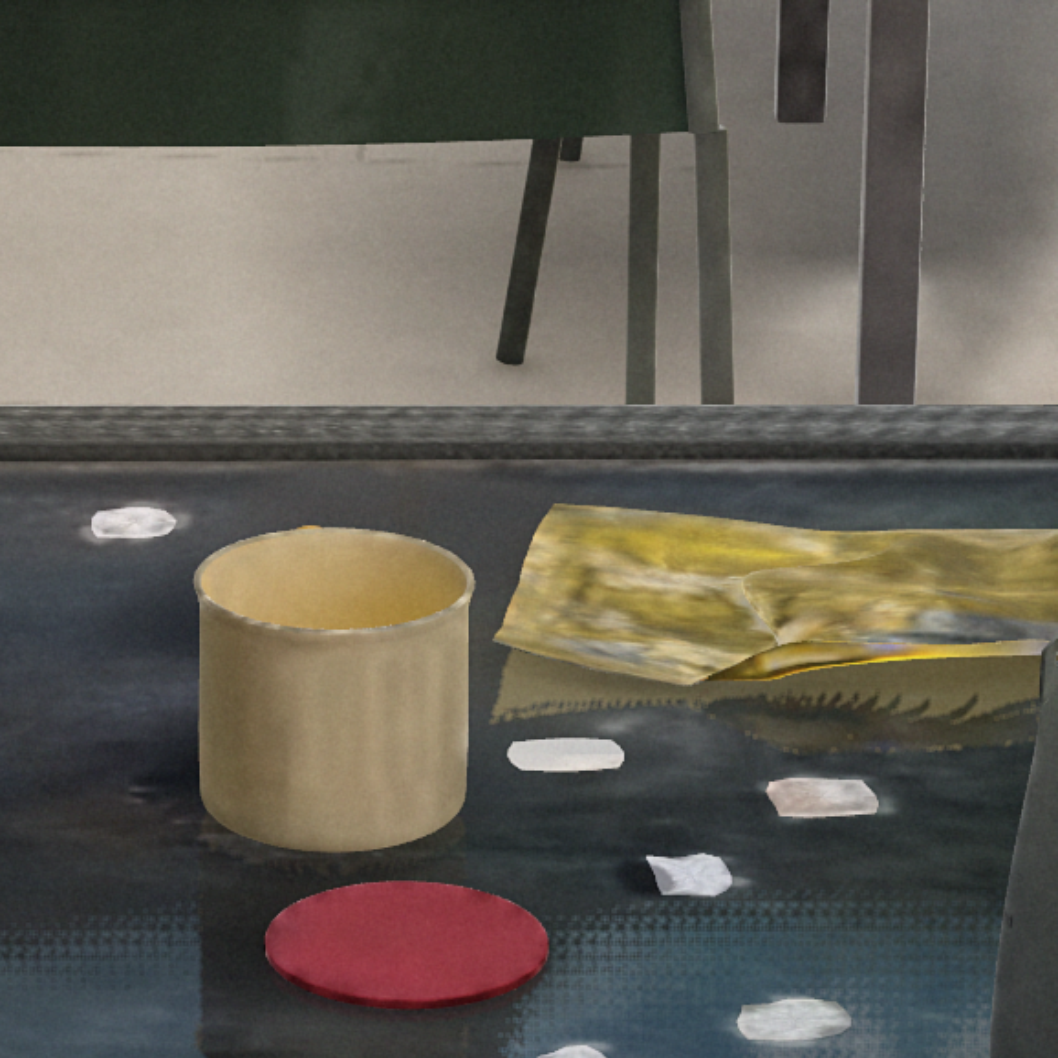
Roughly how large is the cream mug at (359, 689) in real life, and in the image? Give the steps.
Real size ~ 8.8 cm
Opposite edges: (199, 684), (468, 694)
Apparent size = sqrt((468 - 199)**2 + (694 - 684)**2) = 269 px
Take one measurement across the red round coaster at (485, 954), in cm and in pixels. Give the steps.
Real size ~ 9.0 cm
Opposite edges: (263, 945), (548, 945)
Apparent size = 548 - 263 = 285 px
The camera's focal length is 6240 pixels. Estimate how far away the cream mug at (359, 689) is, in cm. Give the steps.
Depth = focal length * real size / apparent size = 6240 * 8.8 / 269 = 204.1 cm
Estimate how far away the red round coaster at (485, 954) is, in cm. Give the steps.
Depth = focal length * real size / apparent size = 6240 * 9.0 / 285 = 197.1 cm
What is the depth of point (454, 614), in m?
2.04
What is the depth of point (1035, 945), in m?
1.83
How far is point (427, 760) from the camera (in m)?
2.05
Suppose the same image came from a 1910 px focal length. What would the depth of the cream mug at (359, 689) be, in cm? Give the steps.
Depth = focal length * real size / apparent size = 1910 * 8.8 / 269 = 62.5 cm
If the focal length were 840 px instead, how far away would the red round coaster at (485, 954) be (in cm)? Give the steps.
Depth = focal length * real size / apparent size = 840 * 9.0 / 285 = 26.5 cm
